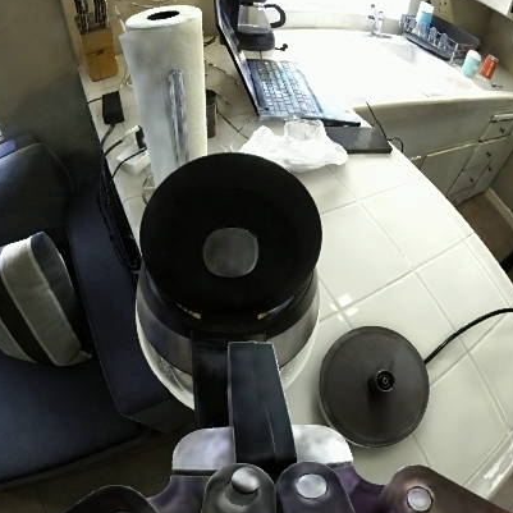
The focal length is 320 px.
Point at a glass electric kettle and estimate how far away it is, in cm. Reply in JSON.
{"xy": [202, 266], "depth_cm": 15.7}
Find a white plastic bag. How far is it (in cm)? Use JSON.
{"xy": [302, 151], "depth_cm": 50.1}
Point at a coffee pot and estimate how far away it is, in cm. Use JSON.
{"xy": [252, 21], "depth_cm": 76.4}
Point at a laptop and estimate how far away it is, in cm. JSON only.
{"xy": [268, 85], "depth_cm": 67.1}
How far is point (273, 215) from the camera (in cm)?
14.2
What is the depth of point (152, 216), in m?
0.148
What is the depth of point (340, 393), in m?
0.333
